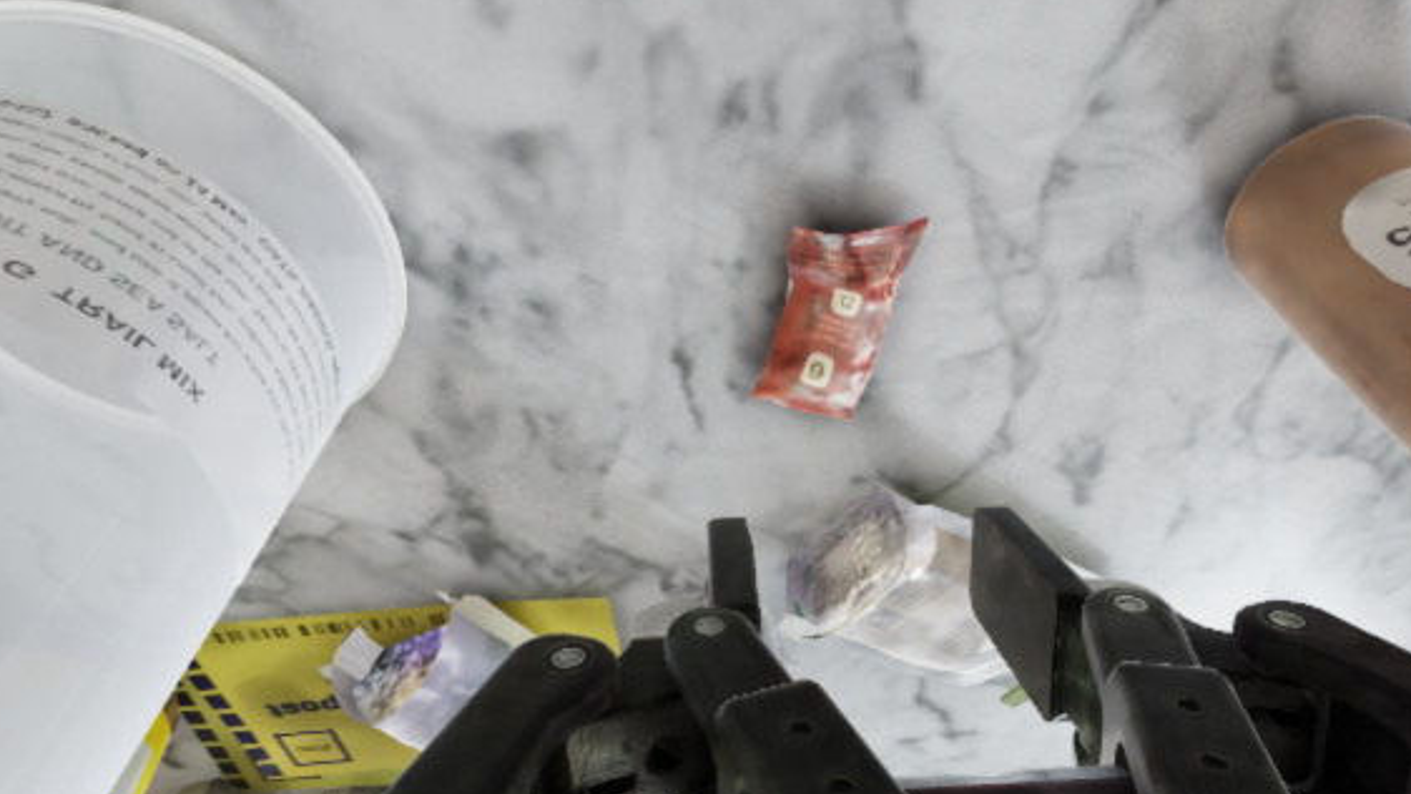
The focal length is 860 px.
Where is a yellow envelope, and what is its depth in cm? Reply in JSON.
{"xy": [219, 742], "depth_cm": 33.5}
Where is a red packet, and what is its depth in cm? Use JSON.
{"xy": [834, 300], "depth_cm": 21.4}
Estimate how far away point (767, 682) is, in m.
0.103
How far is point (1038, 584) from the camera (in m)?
0.134
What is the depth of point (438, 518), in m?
0.269
